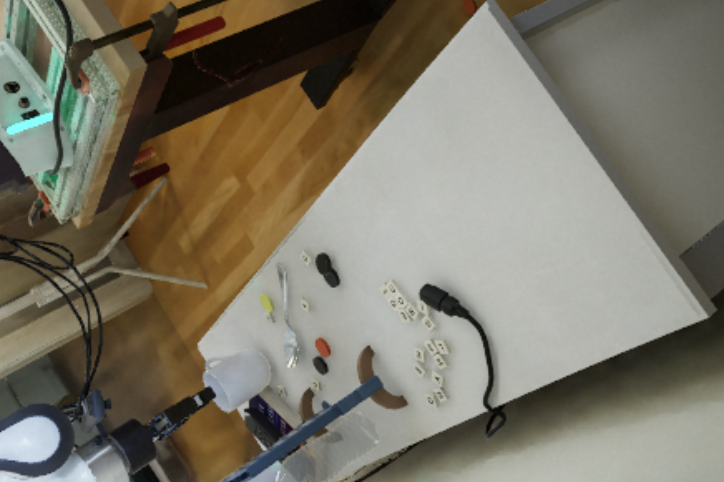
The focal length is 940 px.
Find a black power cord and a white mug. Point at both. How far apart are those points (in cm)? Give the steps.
Black power cord: at (454, 308), depth ≈ 112.1 cm
White mug: at (229, 388), depth ≈ 159.0 cm
Difference in the image plane ≈ 39.8 cm
Depth difference = 159.0 − 112.1 = 46.9 cm
Distance = √(difference in the image plane² + depth difference²) = √(39.8² + 46.9²) = 61.5 cm
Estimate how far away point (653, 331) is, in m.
0.910
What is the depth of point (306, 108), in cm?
239.8
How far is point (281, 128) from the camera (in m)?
2.534
